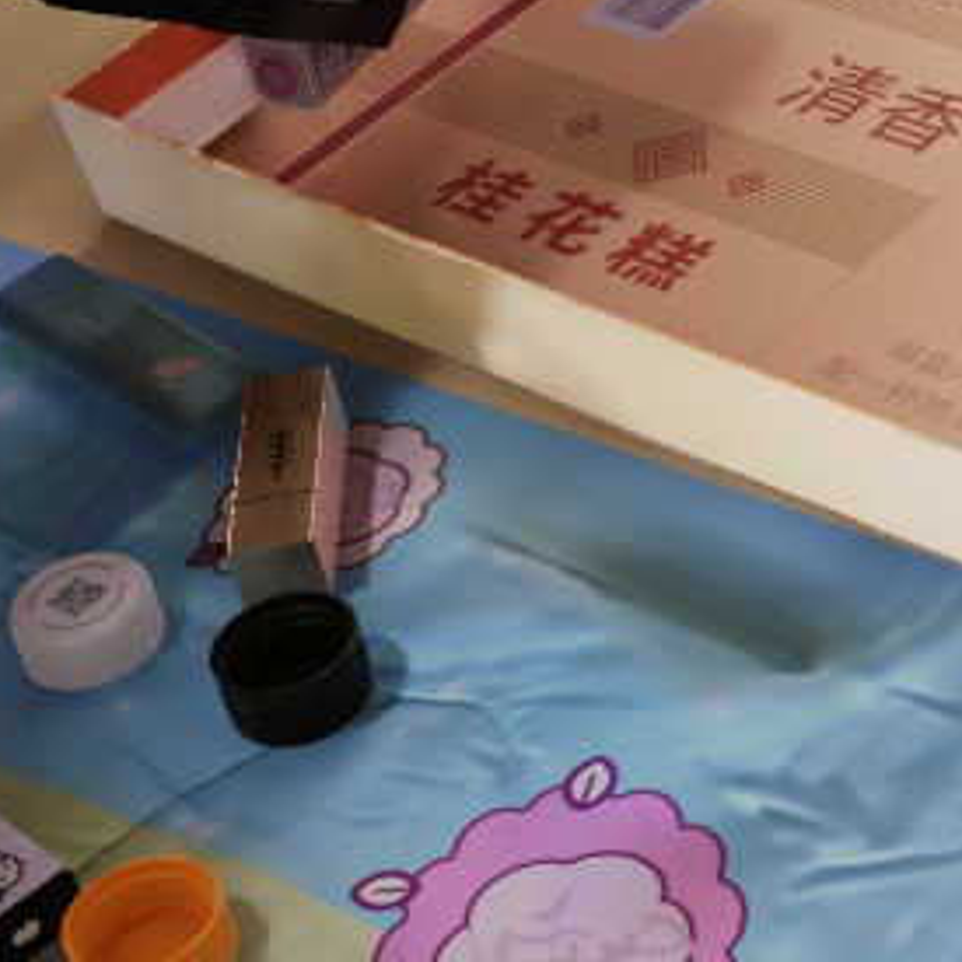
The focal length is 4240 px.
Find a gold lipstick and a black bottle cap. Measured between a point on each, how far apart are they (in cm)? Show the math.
Gold lipstick: at (278, 418), depth: about 89.3 cm
Black bottle cap: at (274, 652), depth: about 85.2 cm
Offset in the image plane: about 4.6 cm
Depth offset = 89.3 - 85.2 = 4.1 cm
Straight-line distance = sqrt(offset in the image plane^2 + depth offset^2) = sqrt(4.6^2 + 4.1^2) = 6.2 cm
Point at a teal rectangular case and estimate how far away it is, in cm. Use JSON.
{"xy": [194, 393], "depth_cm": 91.7}
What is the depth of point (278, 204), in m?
0.937
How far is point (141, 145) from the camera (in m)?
0.966
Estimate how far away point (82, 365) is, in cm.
93.8
